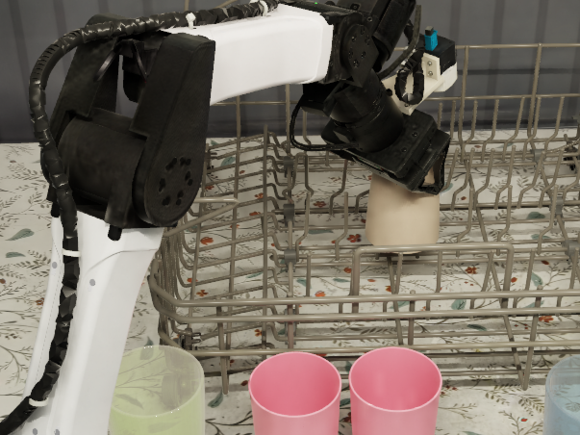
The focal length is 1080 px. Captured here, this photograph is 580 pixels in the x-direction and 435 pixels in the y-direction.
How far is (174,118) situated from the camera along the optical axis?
0.693 metres

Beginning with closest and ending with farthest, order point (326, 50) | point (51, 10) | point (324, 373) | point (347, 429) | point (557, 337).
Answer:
point (326, 50)
point (324, 373)
point (347, 429)
point (557, 337)
point (51, 10)

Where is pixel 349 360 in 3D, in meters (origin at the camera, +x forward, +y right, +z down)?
(1.050, 0.058, 0.138)

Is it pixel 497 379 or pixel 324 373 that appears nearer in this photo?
pixel 324 373

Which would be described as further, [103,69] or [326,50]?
[326,50]

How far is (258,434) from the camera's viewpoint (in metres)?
0.932

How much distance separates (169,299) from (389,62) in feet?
2.068

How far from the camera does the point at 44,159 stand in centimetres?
69.4

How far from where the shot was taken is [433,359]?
109.4 cm

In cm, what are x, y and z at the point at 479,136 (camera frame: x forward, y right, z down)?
(144.7, 25.4, -10.9)

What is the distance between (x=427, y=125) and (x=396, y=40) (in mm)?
87

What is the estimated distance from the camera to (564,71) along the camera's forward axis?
1460 mm

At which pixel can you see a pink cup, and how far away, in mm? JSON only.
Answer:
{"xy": [391, 415], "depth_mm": 895}

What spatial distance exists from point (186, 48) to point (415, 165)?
381 mm

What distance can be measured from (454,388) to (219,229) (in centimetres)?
36.6

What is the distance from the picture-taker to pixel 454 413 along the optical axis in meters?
1.032

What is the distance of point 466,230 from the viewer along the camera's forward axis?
3.773ft

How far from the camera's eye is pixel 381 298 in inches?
36.56
